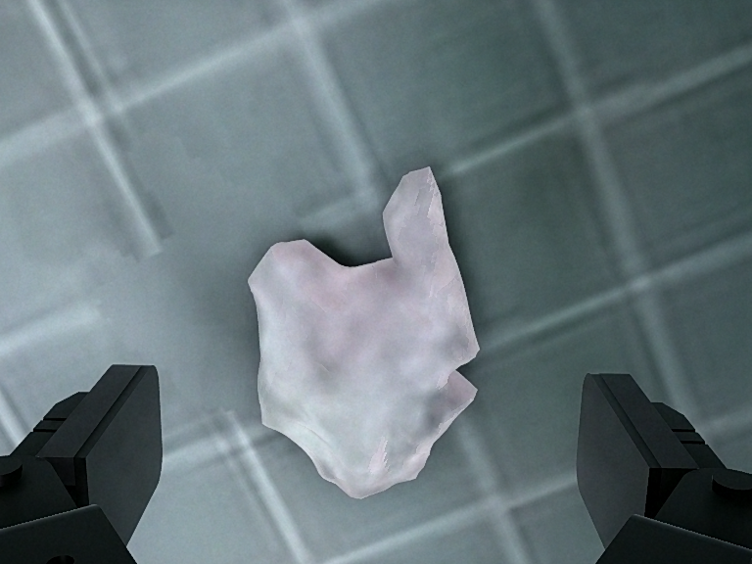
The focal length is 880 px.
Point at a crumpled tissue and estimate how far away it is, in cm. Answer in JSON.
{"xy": [363, 328], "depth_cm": 17.2}
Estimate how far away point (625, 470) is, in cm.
12.6
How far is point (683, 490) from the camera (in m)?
0.107
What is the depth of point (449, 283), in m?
0.174
